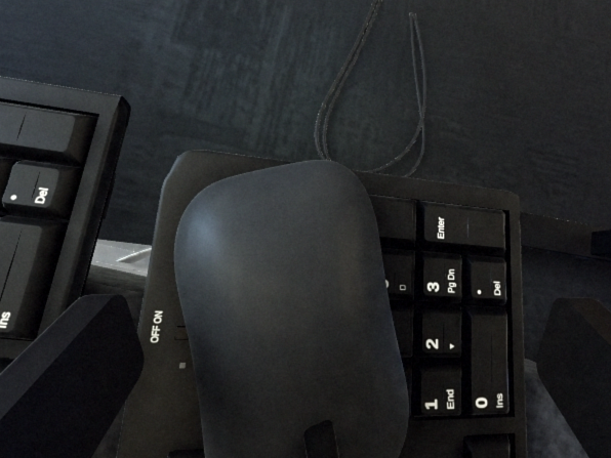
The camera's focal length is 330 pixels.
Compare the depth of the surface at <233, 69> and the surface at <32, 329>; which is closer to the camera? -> The surface at <32, 329> is nearer the lens.
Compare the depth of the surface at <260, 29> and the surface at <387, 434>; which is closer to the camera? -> Pretty sure it's the surface at <387, 434>.
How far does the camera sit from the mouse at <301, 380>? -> 3.0 inches from the camera.
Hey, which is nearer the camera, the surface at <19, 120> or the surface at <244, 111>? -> the surface at <19, 120>
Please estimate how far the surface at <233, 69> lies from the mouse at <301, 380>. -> Straight line: 30.3 inches.
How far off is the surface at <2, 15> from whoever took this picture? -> 29.3 inches or so.
